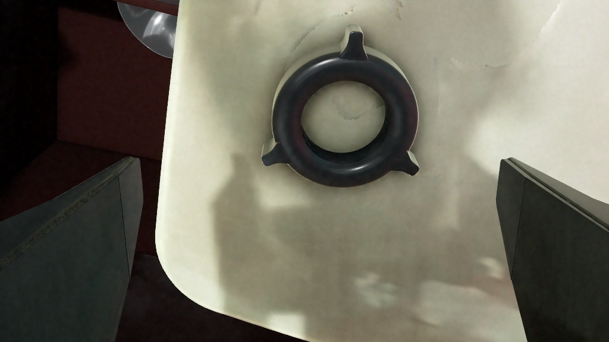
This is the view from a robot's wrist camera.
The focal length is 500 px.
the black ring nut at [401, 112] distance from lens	17.9 centimetres
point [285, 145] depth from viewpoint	18.5 centimetres
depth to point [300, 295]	23.6 centimetres
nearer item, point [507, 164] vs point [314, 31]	point [507, 164]
